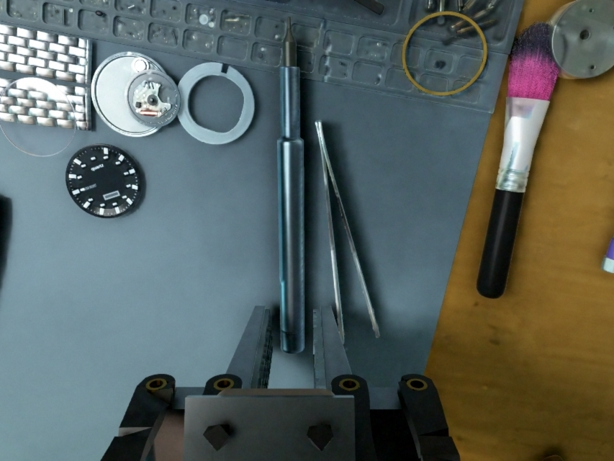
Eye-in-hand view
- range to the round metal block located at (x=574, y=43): 18.1cm
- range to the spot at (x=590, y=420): 24.0cm
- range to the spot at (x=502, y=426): 24.1cm
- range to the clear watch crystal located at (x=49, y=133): 19.4cm
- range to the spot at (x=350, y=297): 21.9cm
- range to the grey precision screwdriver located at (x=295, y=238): 20.0cm
